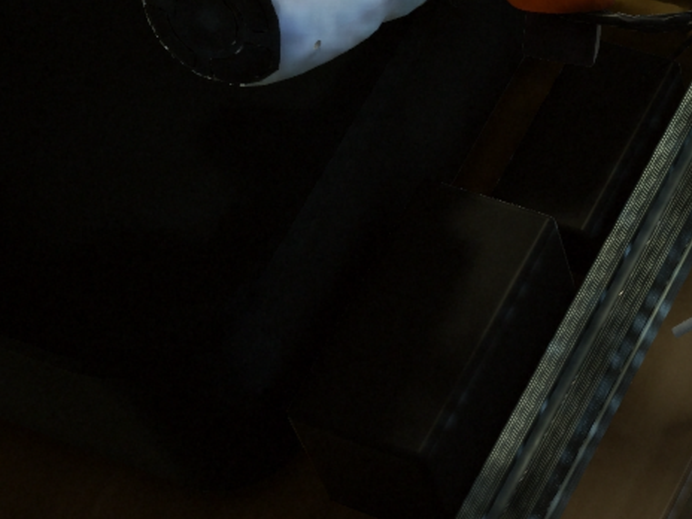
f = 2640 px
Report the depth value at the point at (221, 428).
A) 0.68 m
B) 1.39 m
B
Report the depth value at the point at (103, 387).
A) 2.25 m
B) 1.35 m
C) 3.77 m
B
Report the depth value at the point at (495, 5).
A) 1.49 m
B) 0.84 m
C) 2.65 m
A
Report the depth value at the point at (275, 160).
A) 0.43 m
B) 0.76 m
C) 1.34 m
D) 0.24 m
C
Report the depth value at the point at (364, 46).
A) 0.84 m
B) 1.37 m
B
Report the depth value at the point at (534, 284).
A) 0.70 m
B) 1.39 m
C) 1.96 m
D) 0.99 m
B
